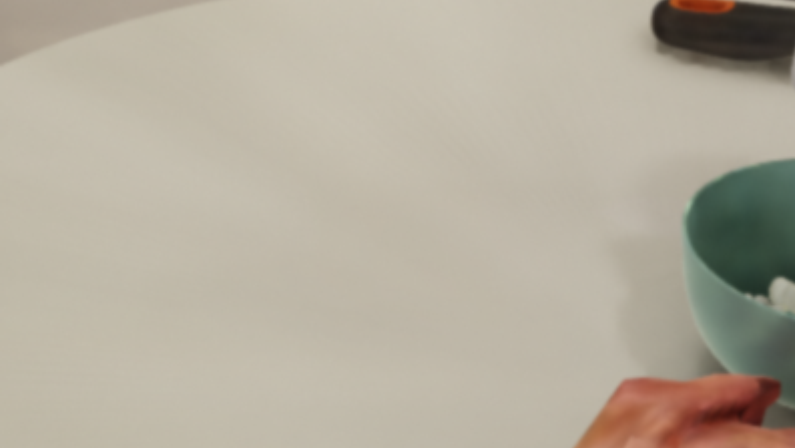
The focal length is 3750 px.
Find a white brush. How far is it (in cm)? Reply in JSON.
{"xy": [719, 27], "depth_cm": 208.9}
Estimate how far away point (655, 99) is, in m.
2.05
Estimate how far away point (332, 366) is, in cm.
176.8
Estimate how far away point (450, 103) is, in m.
2.02
